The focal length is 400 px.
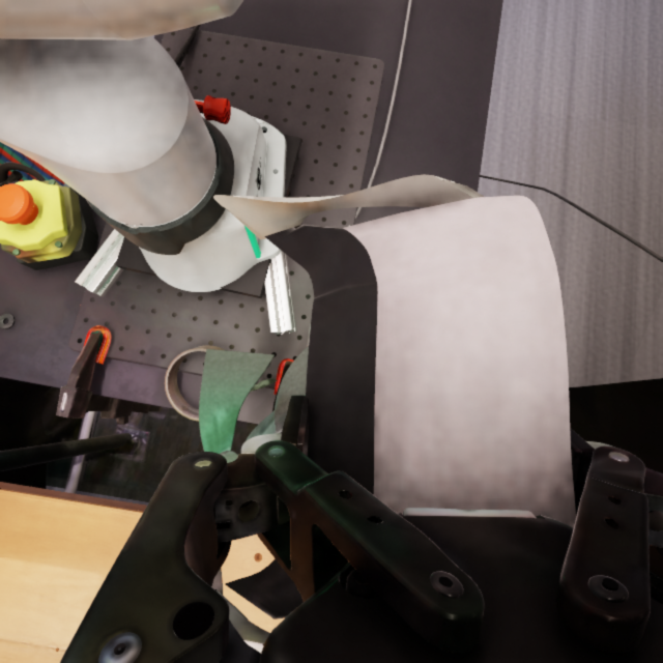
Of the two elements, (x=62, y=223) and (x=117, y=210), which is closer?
(x=117, y=210)

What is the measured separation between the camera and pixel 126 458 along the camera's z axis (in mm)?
1275

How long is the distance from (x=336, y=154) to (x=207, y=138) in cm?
24.5

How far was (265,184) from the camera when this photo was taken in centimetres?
46.9

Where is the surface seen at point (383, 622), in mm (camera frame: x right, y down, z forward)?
(9, 48, 67)

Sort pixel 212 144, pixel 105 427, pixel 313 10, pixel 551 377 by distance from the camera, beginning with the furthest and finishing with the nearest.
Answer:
pixel 105 427, pixel 313 10, pixel 212 144, pixel 551 377

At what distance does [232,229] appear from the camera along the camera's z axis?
38.2 cm

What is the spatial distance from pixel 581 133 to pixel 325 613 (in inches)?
73.11

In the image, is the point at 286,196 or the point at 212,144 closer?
the point at 212,144

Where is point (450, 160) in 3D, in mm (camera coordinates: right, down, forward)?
(156, -226, 532)

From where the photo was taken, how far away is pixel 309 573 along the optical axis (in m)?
0.089

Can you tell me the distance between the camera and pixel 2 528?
1.432 ft

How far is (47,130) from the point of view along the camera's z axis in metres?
0.220

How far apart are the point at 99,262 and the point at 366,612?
50.3 centimetres

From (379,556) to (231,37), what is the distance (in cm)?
66.6

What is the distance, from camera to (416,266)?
5.90 inches

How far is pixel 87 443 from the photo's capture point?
1052 mm
